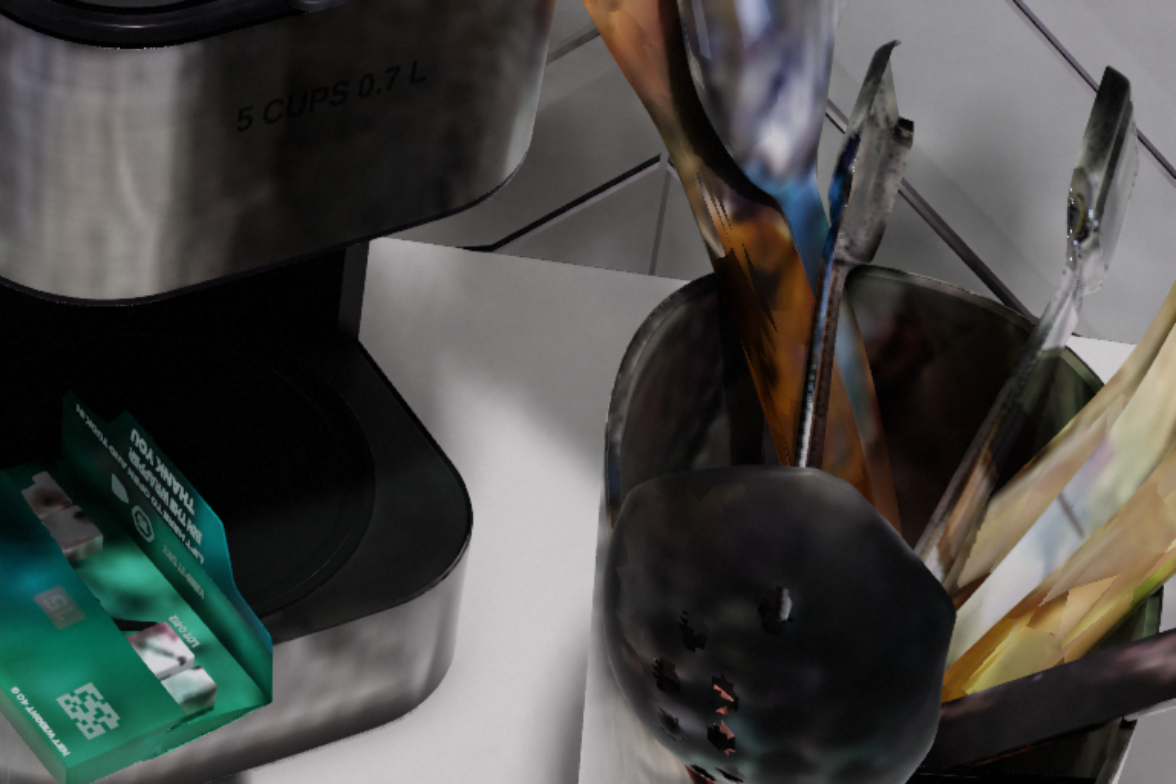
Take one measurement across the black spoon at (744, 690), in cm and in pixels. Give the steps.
Physical size: about 5.8 cm
Edges: (615, 679), (940, 709)
Apparent size = sqrt((940 - 615)^2 + (709 - 679)^2) = 326 px
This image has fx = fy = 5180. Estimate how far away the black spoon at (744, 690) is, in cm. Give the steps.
Distance from the camera = focal length * physical size / apparent size = 5180 * 5.8 / 326 = 92.2 cm
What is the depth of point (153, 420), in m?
1.283
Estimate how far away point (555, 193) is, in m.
1.384
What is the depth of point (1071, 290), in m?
1.160
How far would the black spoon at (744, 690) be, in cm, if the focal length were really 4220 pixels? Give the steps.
Distance from the camera = focal length * physical size / apparent size = 4220 * 5.8 / 326 = 75.1 cm
